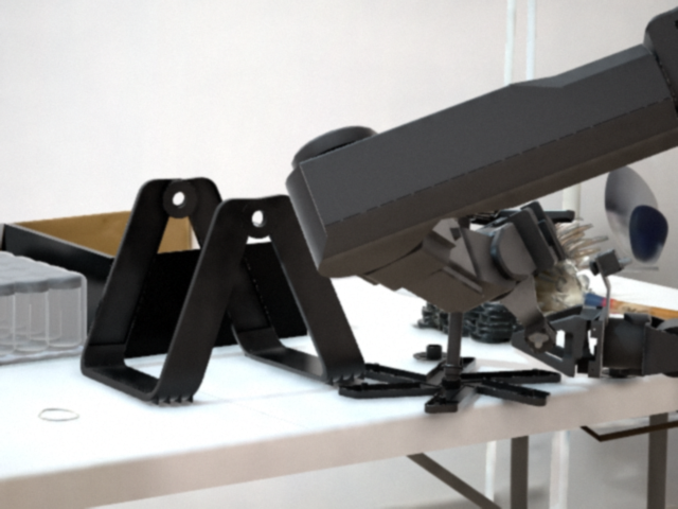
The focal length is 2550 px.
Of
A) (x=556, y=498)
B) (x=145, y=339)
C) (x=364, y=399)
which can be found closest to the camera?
(x=364, y=399)

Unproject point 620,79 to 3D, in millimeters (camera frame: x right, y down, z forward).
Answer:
(243, -152, 2209)

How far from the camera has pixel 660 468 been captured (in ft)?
10.796

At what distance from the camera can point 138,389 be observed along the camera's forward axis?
2.827 meters

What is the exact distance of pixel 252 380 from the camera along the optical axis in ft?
9.625

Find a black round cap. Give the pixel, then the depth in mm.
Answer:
(430, 355), 3043 mm

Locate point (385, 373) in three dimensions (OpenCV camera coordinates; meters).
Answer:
(0.053, 0.138, 2.960)

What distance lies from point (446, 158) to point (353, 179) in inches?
3.24

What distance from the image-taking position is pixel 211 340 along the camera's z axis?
280.7 centimetres

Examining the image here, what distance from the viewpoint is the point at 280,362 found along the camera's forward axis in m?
2.988

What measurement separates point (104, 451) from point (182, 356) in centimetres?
22.8

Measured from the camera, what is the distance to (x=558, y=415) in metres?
2.890

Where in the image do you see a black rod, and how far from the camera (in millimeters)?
[453, 355], 2889 millimeters

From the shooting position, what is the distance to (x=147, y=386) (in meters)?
2.847

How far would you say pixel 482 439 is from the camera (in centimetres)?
283.0

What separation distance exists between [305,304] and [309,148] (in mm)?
648

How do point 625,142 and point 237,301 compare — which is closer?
point 625,142

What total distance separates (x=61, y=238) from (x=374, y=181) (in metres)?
1.147

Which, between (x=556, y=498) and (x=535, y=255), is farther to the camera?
(x=556, y=498)
